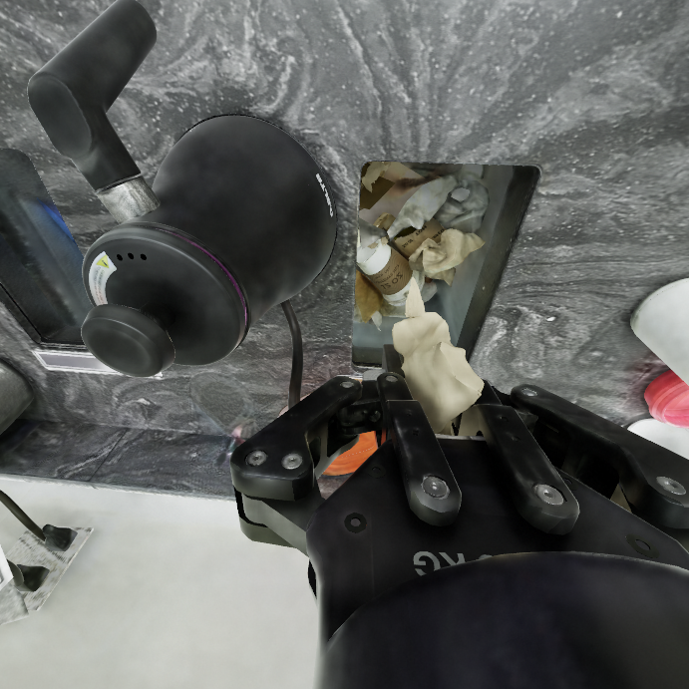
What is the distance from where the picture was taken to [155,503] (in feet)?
1.50

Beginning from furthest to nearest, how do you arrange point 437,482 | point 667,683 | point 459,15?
point 459,15, point 437,482, point 667,683

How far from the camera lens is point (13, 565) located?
33.2cm

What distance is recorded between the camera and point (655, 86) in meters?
0.21

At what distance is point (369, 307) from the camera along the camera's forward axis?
2.077 ft

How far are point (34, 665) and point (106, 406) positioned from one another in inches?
11.92

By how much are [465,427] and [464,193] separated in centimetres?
43.8

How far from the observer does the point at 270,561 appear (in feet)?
1.33

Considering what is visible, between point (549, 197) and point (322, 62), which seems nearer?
point (322, 62)

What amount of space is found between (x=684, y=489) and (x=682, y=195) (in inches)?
11.79

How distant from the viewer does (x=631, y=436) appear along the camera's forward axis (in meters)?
0.10

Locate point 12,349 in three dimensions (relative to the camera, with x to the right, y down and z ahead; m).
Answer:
(-0.478, 0.007, 0.420)

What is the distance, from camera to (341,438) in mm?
125

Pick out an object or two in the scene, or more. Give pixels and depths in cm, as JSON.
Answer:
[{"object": "black kettle", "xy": [270, 212], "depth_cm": 18.1}]

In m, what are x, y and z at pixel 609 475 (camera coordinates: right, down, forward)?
(0.088, 0.044, 0.104)

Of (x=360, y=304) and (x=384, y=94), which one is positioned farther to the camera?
(x=360, y=304)

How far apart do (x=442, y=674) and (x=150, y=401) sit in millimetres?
550

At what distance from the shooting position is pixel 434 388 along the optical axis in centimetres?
11.5
